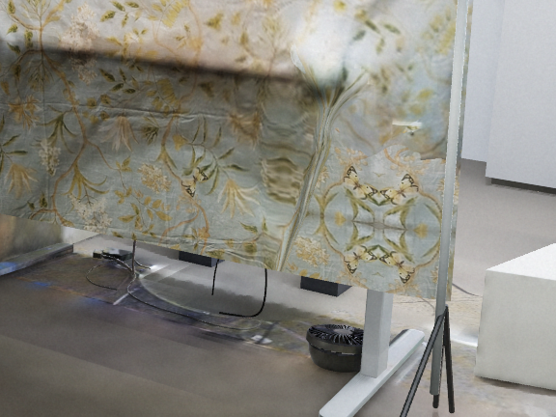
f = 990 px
the floor fan at <332, 343> → the spot at pixel <218, 191> length (metres): 0.59
the floor fan at <332, 343> depth estimate (metres): 2.76
depth at the spot at pixel <148, 55> (metres): 2.44
est. distance the spot at pixel <465, 240> to the spot at pixel <41, 325> (metres): 1.85
est. distance the spot at pixel <153, 340> to the spot at pixel <436, 200> (metres): 1.08
estimated depth of the spot at pixel <41, 325> (metres): 3.00
distance between the spot at pixel <148, 55> and the spot at pixel <420, 92> (metres): 0.70
